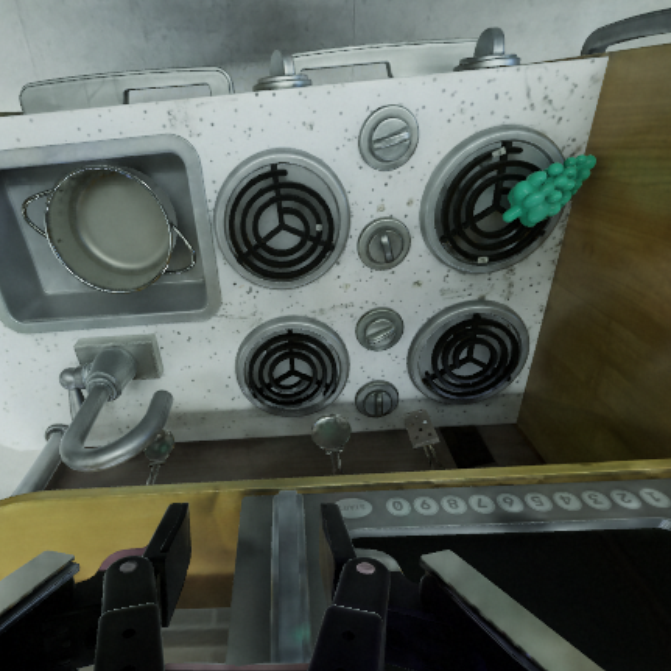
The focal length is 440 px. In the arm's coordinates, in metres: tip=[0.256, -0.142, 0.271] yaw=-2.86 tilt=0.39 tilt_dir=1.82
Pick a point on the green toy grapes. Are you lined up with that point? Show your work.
Green toy grapes: at (553, 186)
Where the gripper would land: (271, 253)
Offset right in the image ≈ 0.235 m
Offset up in the image ≈ 0.072 m
Image right, in the arm's axes = (cos(yaw), sin(yaw)) = (cos(-2.86), sin(-2.86)) = (-0.961, -0.278)
Image up, in the arm's axes = (-sin(yaw), cos(yaw)) = (0.278, -0.961)
Move = offset right × image right + offset up × image up = 0.235 × (-0.961, -0.278) + 0.072 × (0.278, -0.961) = (-0.206, -0.135) m
New position = tip + move = (0.256, -0.142) + (-0.206, -0.135) = (0.050, -0.277) m
Length of the move = √((-0.206)² + (-0.135)²) = 0.246 m
Lined up (within 0.02 m)? 0.246 ≥ 0.02, so no
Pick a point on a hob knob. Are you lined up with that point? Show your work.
Hob knob: at (391, 139)
Where the gripper would land: (271, 253)
Offset right in the image ≈ 0.103 m
Offset up in the image ≈ 0.104 m
Image right, in the arm's axes = (cos(yaw), sin(yaw)) = (cos(-2.86), sin(-2.86)) = (-0.961, -0.278)
Image up, in the arm's axes = (-sin(yaw), cos(yaw)) = (0.278, -0.961)
Move = offset right × image right + offset up × image up = 0.103 × (-0.961, -0.278) + 0.104 × (0.278, -0.961) = (-0.070, -0.129) m
New position = tip + move = (0.256, -0.142) + (-0.070, -0.129) = (0.186, -0.271) m
Length of the move = √((-0.070)² + (-0.129)²) = 0.147 m
Lined up (within 0.02 m)? 0.147 ≥ 0.02, so no
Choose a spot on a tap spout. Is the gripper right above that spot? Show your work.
Tap spout: at (86, 460)
Where the gripper would land: (271, 253)
Offset right in the image ≈ -0.144 m
Offset up in the image ≈ -0.112 m
Image right, in the arm's axes = (cos(yaw), sin(yaw)) = (cos(-2.86), sin(-2.86)) = (-0.961, -0.278)
Image up, in the arm's axes = (-sin(yaw), cos(yaw)) = (0.278, -0.961)
Move = offset right × image right + offset up × image up = -0.144 × (-0.961, -0.278) + (-0.112) × (0.278, -0.961) = (0.107, 0.148) m
New position = tip + move = (0.256, -0.142) + (0.107, 0.148) = (0.363, 0.006) m
Length of the move = √(0.107² + 0.148²) = 0.183 m
Lined up (within 0.02 m)? 0.183 ≥ 0.02, so no
